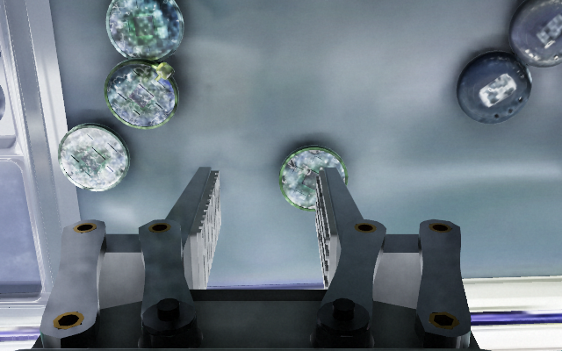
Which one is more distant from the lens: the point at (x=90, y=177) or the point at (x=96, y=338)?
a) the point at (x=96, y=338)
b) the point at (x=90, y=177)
b
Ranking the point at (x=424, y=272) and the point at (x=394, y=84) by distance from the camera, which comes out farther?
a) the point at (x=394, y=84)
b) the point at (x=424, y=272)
a
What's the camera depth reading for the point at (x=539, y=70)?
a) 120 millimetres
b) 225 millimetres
b
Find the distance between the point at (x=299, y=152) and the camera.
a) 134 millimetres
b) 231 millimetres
b
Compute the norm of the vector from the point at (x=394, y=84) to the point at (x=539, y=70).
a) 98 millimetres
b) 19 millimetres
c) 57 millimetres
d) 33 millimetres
c
